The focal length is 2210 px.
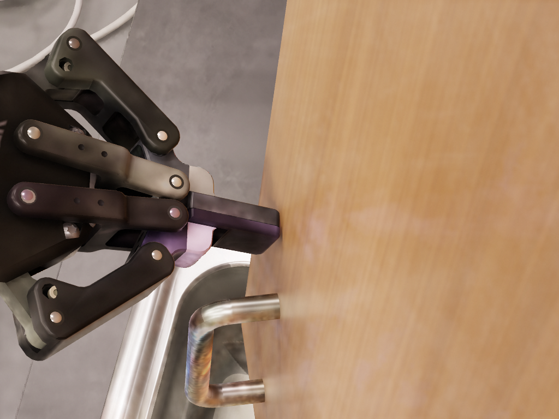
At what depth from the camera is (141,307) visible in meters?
1.561

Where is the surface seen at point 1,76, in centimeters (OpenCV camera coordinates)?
(-10.1, -4.8, 80.6)

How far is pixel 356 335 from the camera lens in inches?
26.46

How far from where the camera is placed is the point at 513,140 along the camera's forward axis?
0.440 m

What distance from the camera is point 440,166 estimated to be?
516 mm

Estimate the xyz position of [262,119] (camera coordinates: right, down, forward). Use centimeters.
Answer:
(-1.2, -6.7, 163.5)

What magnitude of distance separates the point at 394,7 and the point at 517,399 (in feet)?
0.432

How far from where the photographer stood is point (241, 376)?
1681 mm

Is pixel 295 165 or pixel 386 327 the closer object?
pixel 386 327

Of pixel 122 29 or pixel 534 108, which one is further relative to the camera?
pixel 122 29

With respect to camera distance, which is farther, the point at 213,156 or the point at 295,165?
the point at 213,156

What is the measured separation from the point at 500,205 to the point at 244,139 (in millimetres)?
1173

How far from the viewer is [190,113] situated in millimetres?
1633

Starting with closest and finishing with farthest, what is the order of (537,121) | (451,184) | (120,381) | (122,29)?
(537,121) → (451,184) → (120,381) → (122,29)

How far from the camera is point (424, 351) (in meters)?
0.561

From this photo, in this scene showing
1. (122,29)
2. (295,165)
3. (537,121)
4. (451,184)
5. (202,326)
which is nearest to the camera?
(537,121)

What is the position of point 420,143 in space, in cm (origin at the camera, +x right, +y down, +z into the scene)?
(3.4, -1.6, 53.8)

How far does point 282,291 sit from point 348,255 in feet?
0.584

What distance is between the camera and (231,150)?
5.323ft

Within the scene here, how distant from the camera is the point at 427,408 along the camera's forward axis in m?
0.566

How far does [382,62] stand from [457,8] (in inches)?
3.94

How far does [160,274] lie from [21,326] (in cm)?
5.3

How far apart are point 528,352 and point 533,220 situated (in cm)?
3.1
